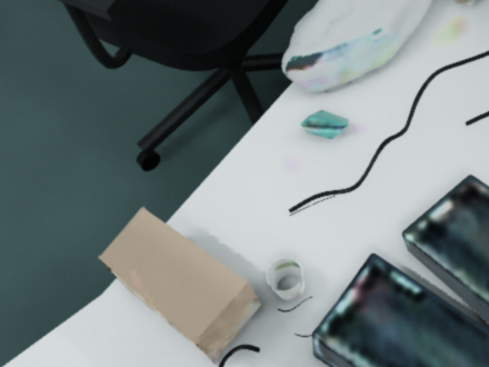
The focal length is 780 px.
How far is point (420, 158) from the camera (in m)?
1.05
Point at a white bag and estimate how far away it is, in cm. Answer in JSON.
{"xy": [360, 28], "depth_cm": 108.1}
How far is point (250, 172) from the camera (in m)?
1.09
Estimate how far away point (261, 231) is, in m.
1.04
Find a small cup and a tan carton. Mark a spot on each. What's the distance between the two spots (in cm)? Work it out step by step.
Small cup: pixel (288, 279), depth ~ 100.1 cm
Tan carton: pixel (186, 276), depth ~ 91.9 cm
Difference in the image plane ~ 11.8 cm
Depth difference = 100.1 - 91.9 = 8.2 cm
Straight-line distance = sqrt(difference in the image plane**2 + depth difference**2) = sqrt(11.8**2 + 8.2**2) = 14.4 cm
